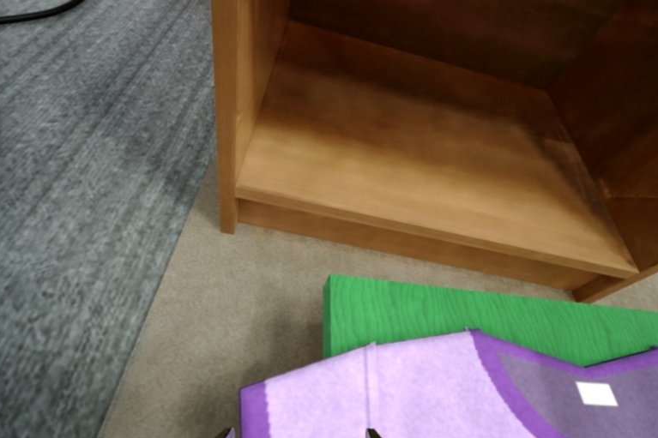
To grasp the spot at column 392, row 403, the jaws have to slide right.
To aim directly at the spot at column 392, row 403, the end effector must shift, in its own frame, down.
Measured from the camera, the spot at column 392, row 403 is 7.2 inches away.
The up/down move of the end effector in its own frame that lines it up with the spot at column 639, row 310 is 0.6 inches down.
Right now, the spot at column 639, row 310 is 12.1 inches from the gripper tips.
